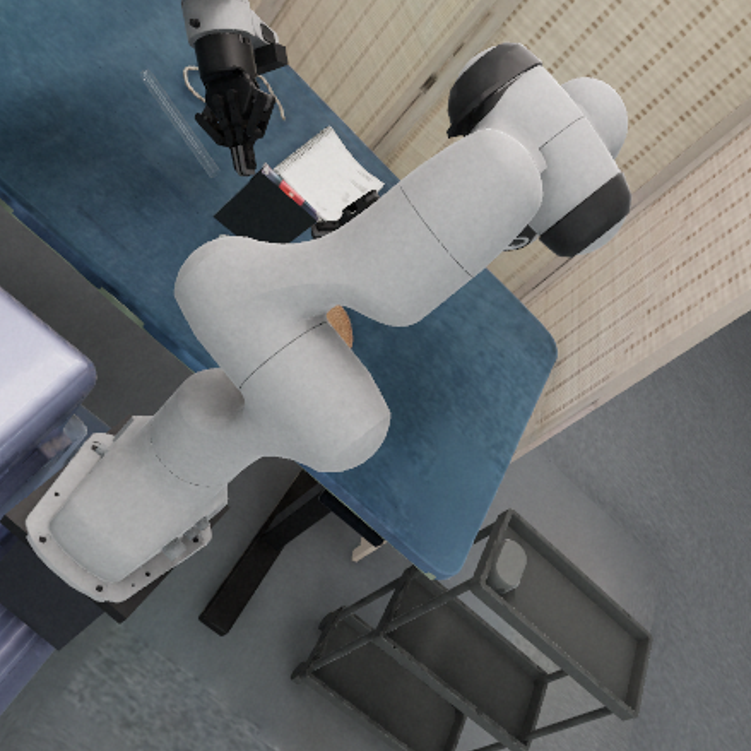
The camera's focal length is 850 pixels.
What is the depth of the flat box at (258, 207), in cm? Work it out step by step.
Physical size: about 9.8 cm
Edges: (239, 190), (292, 239)
Size in the image = sqrt((292 - 239)^2 + (239 - 190)^2) = 72 px
Depth = focal length * physical size / size in the image = 850 * 9.8 / 72 = 115.7 cm
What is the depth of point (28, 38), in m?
1.25
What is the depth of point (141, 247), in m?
1.22
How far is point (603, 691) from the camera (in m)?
1.55
